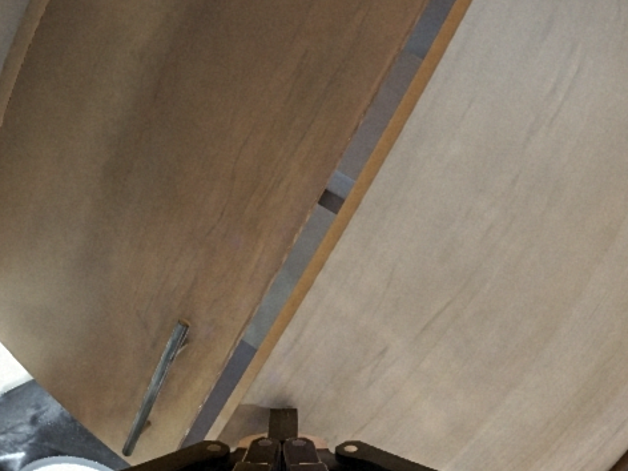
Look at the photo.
| the cabinet door seen at (188, 19) depth value | 13 inches |
| depth of pixel (491, 234) | 7 inches |
| pixel (17, 117) depth value | 16 inches |
